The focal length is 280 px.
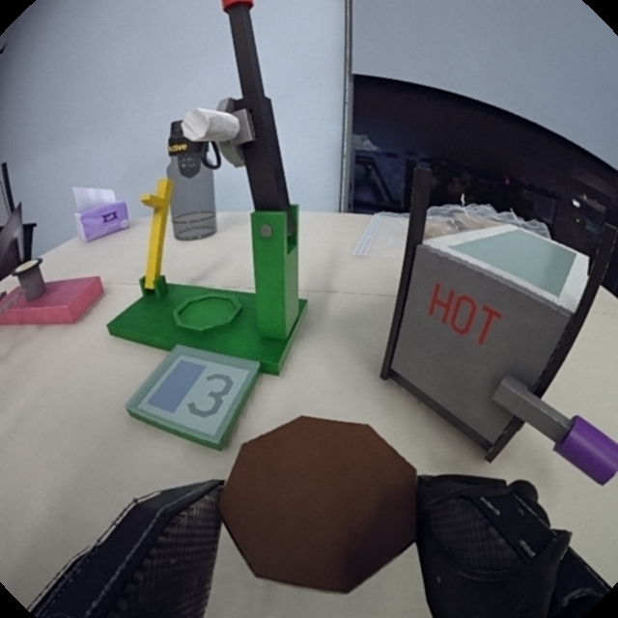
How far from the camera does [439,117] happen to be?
52.5 cm

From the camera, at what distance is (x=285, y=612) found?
6.2cm

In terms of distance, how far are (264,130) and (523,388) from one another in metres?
0.178

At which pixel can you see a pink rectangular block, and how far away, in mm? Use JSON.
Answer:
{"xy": [69, 305], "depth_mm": 207}

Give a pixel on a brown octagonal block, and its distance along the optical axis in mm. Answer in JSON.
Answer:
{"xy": [361, 498], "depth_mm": 51}

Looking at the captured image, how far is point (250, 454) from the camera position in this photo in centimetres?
6.1

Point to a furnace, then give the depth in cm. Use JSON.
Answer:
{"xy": [463, 312], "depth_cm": 11.3}

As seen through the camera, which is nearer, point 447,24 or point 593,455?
point 593,455

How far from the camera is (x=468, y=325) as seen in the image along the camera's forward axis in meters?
0.112

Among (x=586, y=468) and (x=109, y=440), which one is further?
(x=109, y=440)

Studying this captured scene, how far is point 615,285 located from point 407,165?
48.45 inches

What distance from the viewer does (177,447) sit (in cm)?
12.7

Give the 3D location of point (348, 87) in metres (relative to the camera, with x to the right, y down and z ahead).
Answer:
(0.087, -0.490, 0.491)

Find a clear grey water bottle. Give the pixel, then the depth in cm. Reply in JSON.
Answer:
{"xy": [199, 206], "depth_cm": 40.8}

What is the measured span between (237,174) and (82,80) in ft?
3.683

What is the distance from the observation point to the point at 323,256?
0.368 meters

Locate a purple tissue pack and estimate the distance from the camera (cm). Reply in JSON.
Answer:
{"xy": [104, 214], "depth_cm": 48.1}

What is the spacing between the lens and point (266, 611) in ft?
0.204

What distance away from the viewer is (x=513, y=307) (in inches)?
3.62

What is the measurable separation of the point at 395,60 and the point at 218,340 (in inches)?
26.38

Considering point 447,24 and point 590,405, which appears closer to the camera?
point 590,405

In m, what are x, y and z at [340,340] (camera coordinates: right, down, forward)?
(0.024, 0.024, 0.214)
